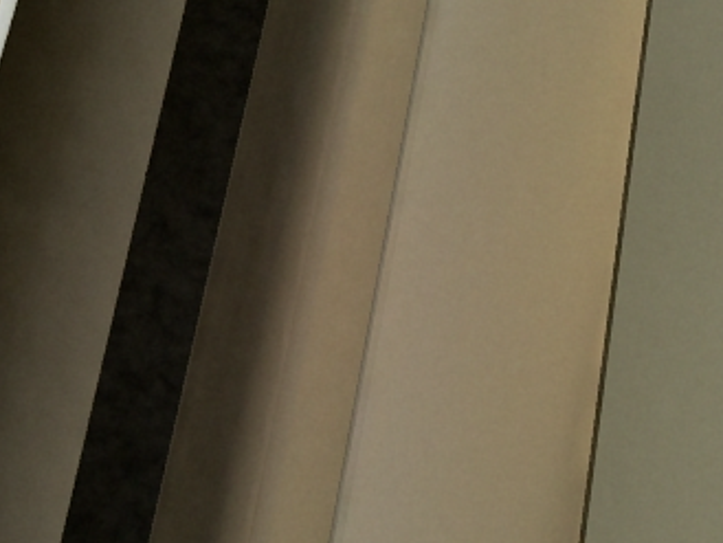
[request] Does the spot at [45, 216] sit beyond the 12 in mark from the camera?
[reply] yes
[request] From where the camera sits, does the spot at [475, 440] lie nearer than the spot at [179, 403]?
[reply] yes
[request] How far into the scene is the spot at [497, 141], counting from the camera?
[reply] Roughly 14.7 in from the viewpoint.
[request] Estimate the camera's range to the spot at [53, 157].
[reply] The depth is 26.3 in.
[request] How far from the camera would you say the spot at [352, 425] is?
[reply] Around 13.8 in.
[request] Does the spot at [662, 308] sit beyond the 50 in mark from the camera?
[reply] no
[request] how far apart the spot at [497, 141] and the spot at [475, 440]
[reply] I get 1.9 in.
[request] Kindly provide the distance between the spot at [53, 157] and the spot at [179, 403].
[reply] My estimate is 32.3 in.
